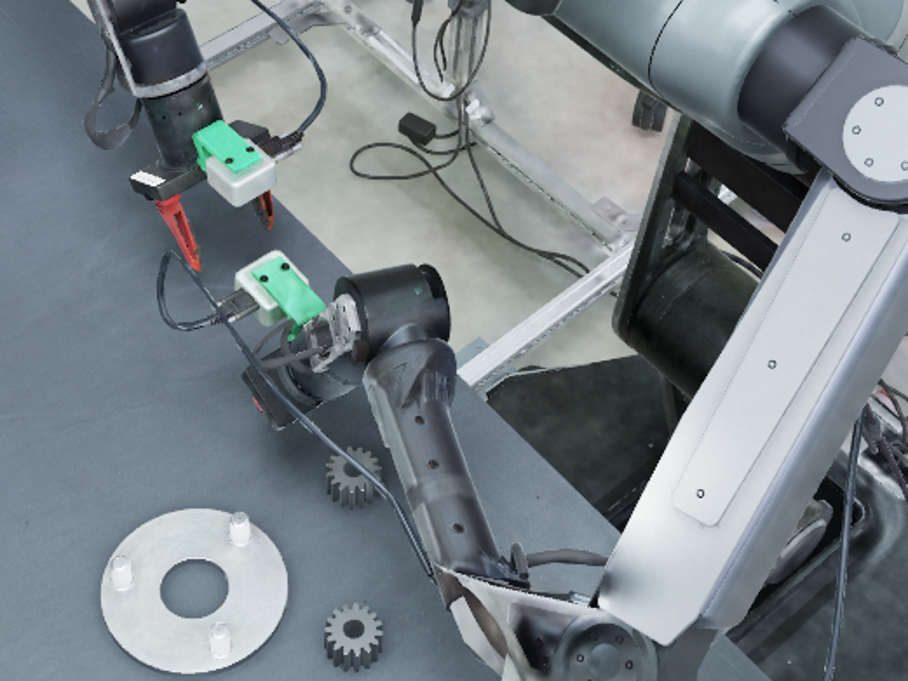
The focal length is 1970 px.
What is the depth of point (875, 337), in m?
1.142
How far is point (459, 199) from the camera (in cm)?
293.8
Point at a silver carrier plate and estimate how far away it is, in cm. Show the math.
Position in the image: (135, 601)
Edges: (101, 593), (287, 593)
Apparent size = 287 − 101 = 186 px
Physical size ≈ 13.7 cm
Depth = focal length × physical size / apparent size = 1970 × 13.7 / 186 = 145.1 cm
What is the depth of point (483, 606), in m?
1.193
